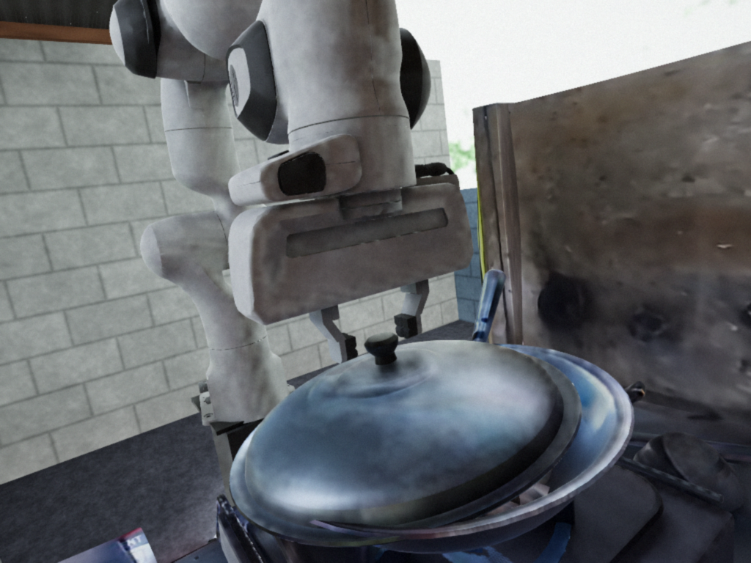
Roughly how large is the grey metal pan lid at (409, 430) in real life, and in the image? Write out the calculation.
Real size ≈ 26.3 cm
Endpoints: (229, 488), (570, 380)
Size in the image = sqrt((570 - 229)^2 + (488 - 380)^2) = 358 px
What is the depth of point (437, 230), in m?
0.36
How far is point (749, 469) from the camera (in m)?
0.52
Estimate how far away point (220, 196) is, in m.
0.77
